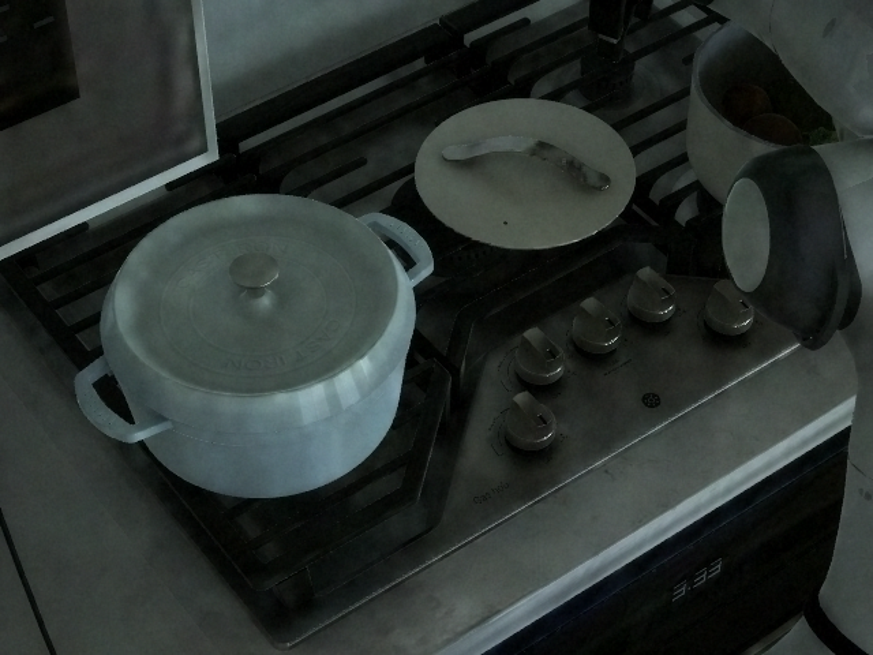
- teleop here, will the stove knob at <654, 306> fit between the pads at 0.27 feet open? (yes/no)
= Yes
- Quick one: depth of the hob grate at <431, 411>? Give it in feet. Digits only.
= 5.3
